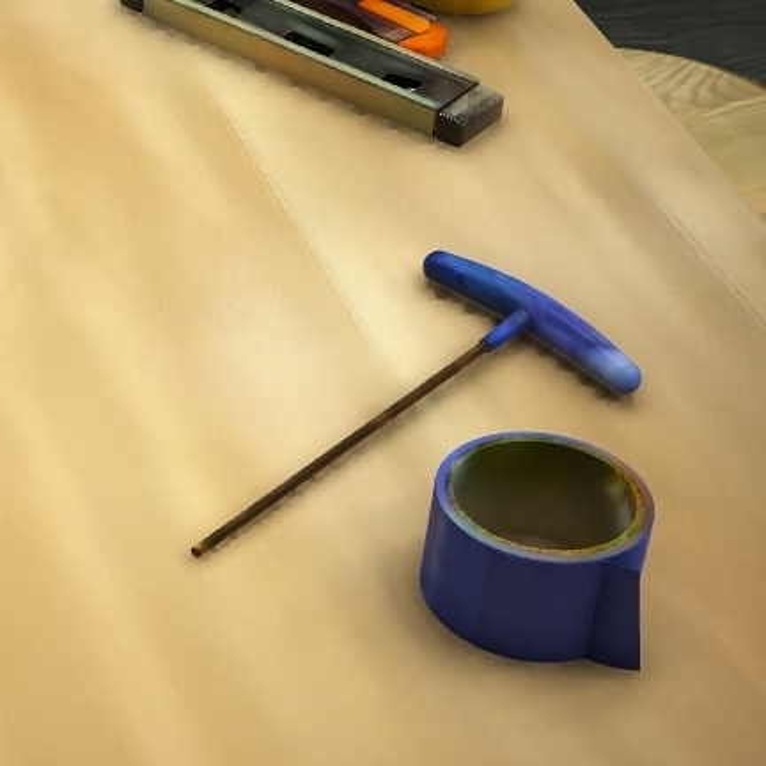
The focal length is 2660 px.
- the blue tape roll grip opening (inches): 3
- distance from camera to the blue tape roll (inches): 41
